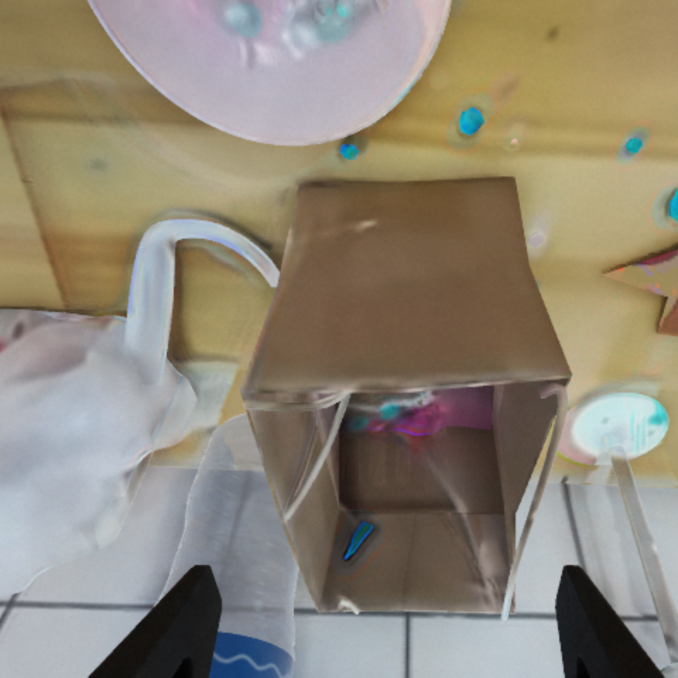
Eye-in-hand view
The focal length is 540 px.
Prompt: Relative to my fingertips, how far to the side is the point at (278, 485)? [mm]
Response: 36 millimeters to the left

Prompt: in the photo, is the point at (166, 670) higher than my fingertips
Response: nope

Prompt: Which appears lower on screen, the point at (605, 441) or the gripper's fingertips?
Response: the gripper's fingertips

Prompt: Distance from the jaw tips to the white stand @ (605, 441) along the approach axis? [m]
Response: around 0.158 meters

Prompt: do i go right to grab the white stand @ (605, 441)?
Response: yep

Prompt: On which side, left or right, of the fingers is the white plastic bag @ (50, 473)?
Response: left

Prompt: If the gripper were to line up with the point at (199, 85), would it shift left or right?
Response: left

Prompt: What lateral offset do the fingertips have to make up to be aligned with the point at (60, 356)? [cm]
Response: 14.4 centimeters to the left

